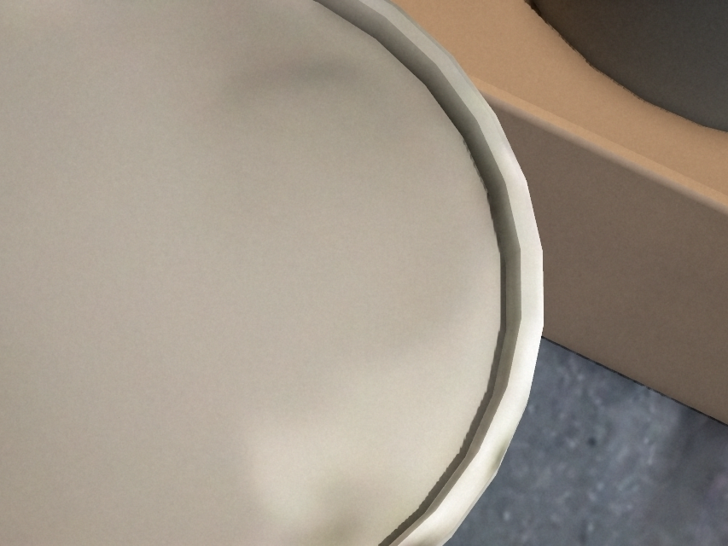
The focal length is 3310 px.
Of the point at 381,88 and the point at 701,211, the one sitting further away is the point at 701,211.
The 3D distance between the point at 585,125 and the point at 701,211 comes to 4.6 inches.
In camera coordinates, the point at 11,159 has a depth of 20.6 inches.
The range from the camera to the point at 245,481 is 19.8 inches.
Seen from the camera, the point at 425,294 lies at a depth of 20.4 inches.
From the viewpoint of this photo, the point at 585,125 is 32.8 inches away.
In this image, the depth of the point at 582,177 is roughly 28.8 inches.
